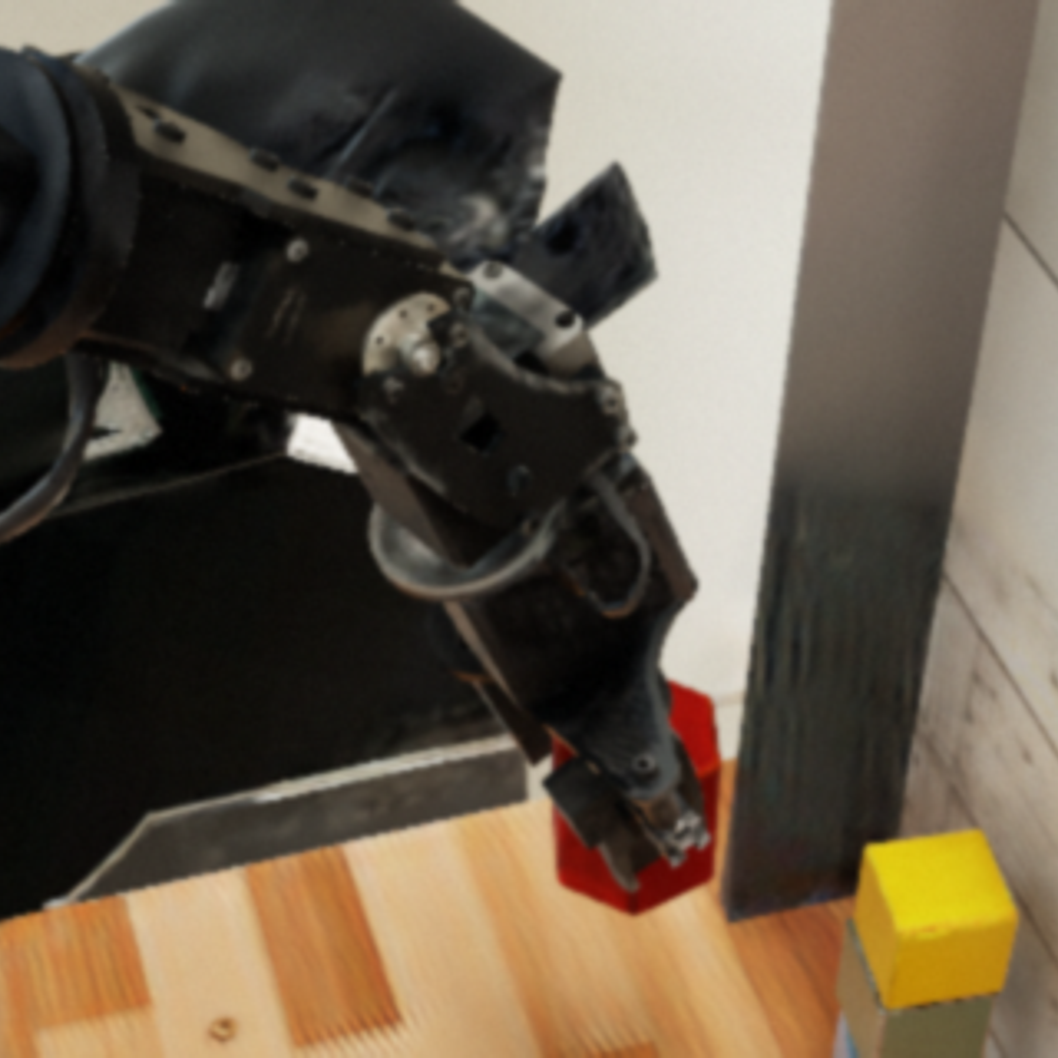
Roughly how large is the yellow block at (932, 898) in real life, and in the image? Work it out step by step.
True span ≈ 3.8 cm
Opposite edges: (922, 836), (948, 998)
Span in pixels = √((948 - 922)² + (998 - 836)²) = 164 px
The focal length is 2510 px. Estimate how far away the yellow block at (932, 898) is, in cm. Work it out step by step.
Distance from the camera = focal length × true span / span in pixels = 2510 × 3.8 / 164 = 58.2 cm
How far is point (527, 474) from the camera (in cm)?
46.4
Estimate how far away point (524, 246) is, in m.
0.93
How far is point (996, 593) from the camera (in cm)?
58.7
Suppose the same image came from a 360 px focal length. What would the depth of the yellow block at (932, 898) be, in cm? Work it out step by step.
Distance from the camera = focal length × true span / span in pixels = 360 × 3.8 / 164 = 8.3 cm
